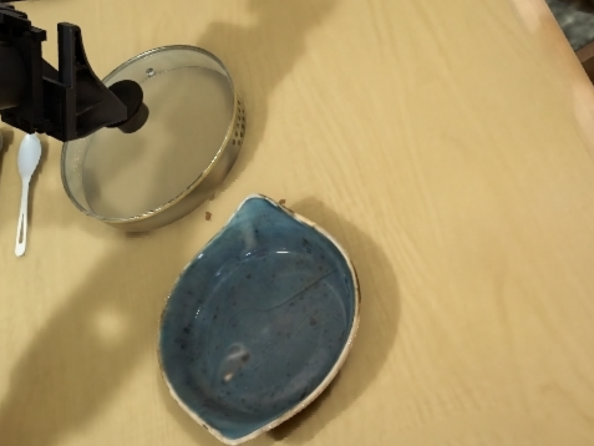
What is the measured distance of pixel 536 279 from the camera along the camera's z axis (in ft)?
2.291

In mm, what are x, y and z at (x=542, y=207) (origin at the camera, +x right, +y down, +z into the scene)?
(190, -12, 723)

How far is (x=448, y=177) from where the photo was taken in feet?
2.529

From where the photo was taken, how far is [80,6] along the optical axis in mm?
1106

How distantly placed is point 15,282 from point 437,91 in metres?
0.466

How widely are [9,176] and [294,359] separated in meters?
0.451

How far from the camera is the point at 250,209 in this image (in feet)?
2.595

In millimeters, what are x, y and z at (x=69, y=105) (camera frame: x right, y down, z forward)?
(-194, -100, 768)

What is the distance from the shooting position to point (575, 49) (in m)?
1.178

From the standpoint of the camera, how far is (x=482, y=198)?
0.748 m

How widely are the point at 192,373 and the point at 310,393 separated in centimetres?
12.4

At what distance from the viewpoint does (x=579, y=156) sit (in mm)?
729

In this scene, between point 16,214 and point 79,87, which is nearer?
point 79,87

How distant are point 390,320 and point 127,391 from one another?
0.247 meters

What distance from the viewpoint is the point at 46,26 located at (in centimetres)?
111.7

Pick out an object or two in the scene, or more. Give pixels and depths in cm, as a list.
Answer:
- white spoon (25, 155): 101.5 cm
- glass lid (160, 172): 85.6 cm
- blue bowl (226, 339): 78.1 cm

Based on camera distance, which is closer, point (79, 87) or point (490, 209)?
point (490, 209)

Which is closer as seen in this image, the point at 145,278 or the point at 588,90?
the point at 588,90
